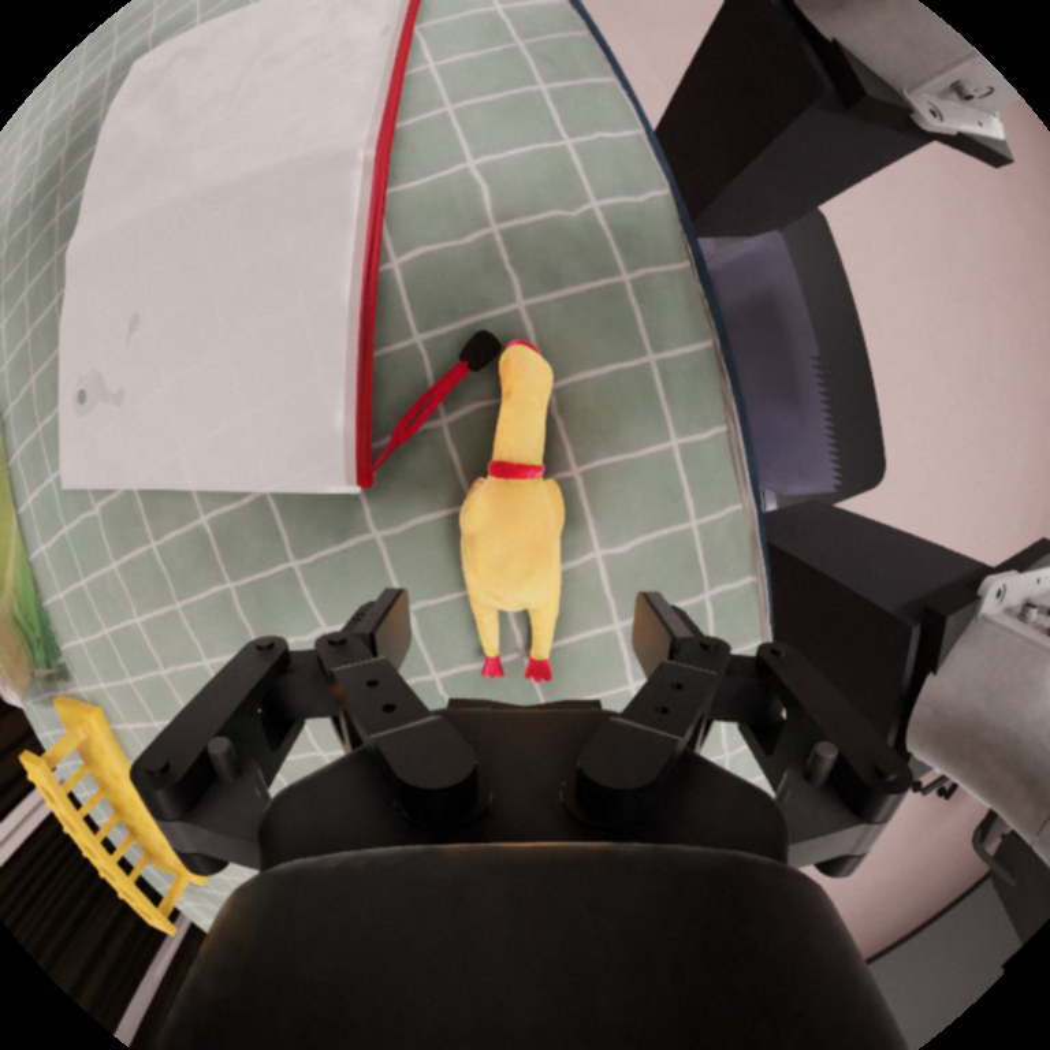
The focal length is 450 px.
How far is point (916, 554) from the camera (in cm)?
30.9
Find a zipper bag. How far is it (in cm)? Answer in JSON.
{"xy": [246, 142], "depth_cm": 14.6}
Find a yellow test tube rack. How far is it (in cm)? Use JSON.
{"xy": [88, 744], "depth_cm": 22.8}
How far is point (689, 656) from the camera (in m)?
0.100
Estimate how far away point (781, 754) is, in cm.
8.1
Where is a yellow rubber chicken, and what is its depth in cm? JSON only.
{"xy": [521, 561], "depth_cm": 17.5}
